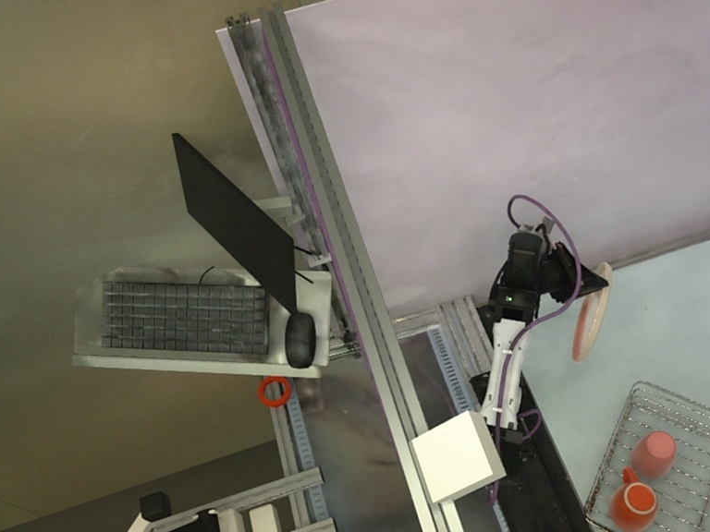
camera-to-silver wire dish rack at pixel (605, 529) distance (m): 1.4
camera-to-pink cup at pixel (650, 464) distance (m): 1.4
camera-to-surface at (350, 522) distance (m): 1.5
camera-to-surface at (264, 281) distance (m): 1.2
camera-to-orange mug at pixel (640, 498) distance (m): 1.3
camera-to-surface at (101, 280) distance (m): 1.4
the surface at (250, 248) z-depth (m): 1.2
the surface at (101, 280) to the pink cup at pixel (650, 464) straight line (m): 1.1
